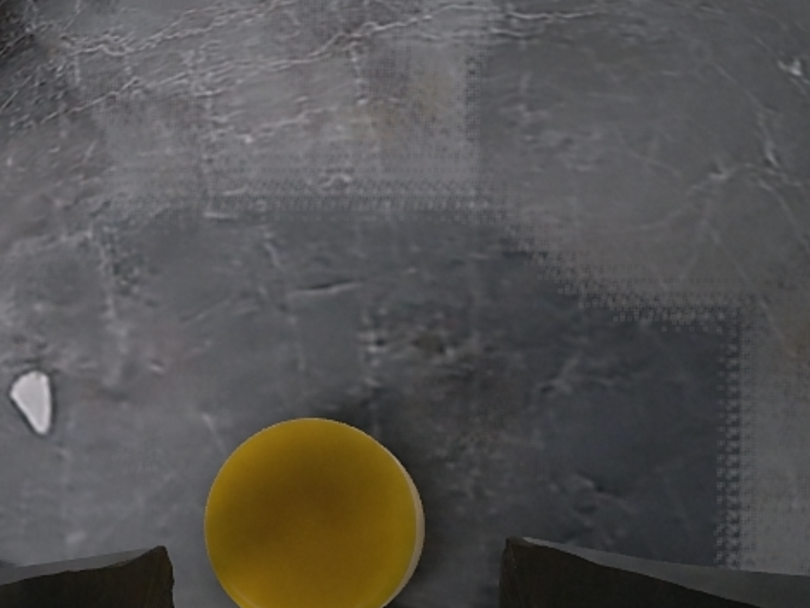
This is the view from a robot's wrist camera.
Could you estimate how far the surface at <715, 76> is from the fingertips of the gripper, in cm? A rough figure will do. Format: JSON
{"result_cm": 12}
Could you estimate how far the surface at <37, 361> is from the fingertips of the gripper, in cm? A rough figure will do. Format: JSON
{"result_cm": 7}
